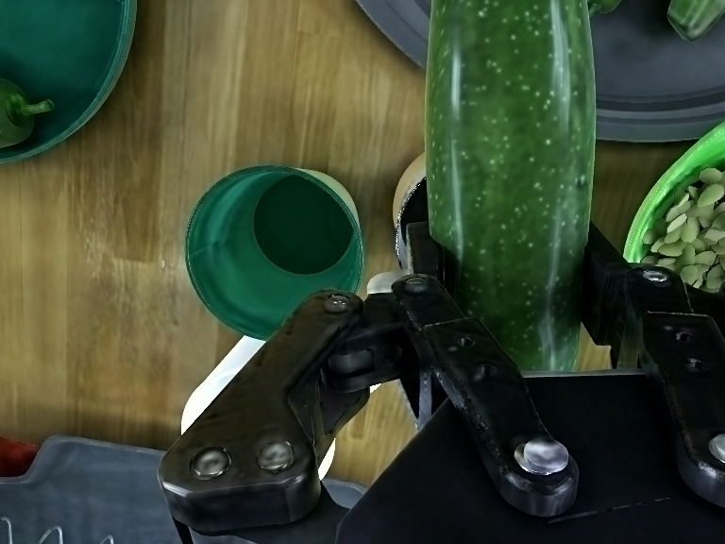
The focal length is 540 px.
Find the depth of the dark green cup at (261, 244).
299 millimeters
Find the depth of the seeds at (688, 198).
274 millimeters
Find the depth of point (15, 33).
288 millimeters
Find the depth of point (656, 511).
74 millimeters
